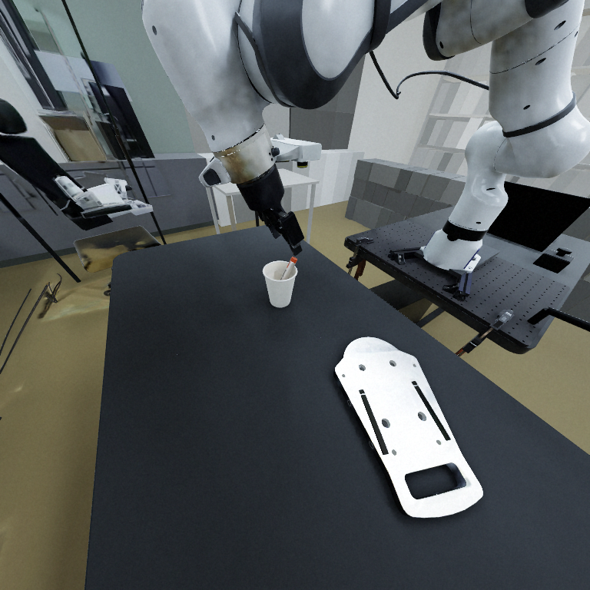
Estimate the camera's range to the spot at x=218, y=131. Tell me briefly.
Close to 24.5 centimetres.
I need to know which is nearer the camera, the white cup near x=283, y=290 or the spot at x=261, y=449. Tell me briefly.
Closer: the spot at x=261, y=449
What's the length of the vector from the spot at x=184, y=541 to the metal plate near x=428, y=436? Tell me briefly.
Estimated: 37.6 centimetres.
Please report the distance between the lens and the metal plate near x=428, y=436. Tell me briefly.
It's roughly 31.7 centimetres from the lens.
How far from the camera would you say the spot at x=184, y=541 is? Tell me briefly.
Somewhere near 24.0 centimetres.
